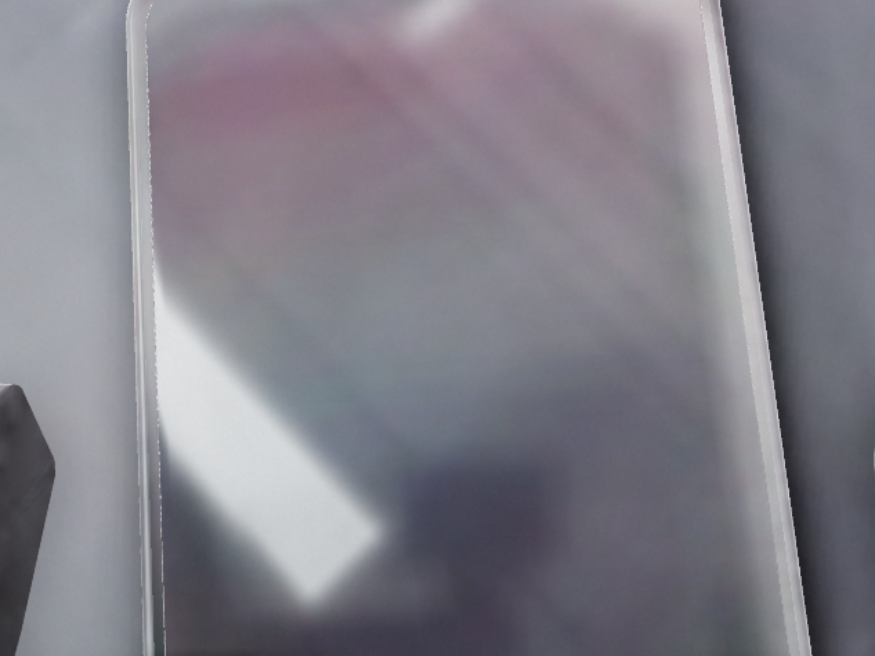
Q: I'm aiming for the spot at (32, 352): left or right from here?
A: Left.
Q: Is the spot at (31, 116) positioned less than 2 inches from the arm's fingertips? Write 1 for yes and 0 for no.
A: 0
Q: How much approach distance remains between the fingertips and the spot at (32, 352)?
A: 2.7 centimeters.
